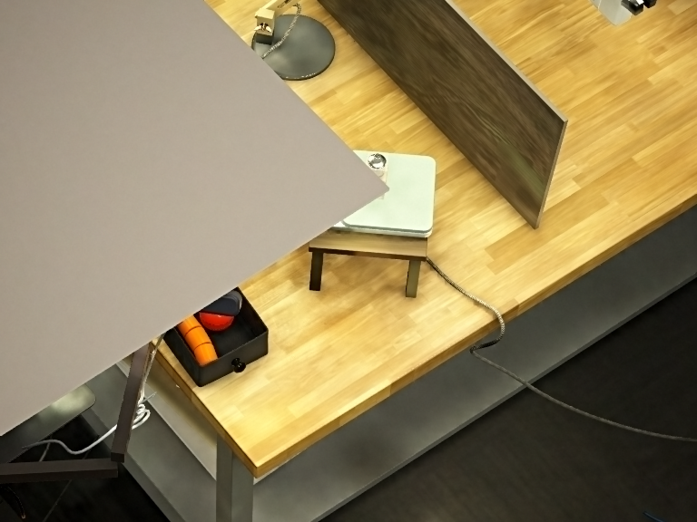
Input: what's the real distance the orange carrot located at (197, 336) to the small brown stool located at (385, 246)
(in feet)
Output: 1.1
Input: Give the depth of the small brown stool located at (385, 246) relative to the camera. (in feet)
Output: 14.4
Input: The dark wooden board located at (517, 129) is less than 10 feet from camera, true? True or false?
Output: false
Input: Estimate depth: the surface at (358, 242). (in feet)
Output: 14.4
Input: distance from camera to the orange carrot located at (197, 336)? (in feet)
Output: 14.4
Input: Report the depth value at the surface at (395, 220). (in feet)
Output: 14.4
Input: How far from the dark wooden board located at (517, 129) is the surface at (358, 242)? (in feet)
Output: 1.1
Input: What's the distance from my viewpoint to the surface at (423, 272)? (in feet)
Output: 14.9
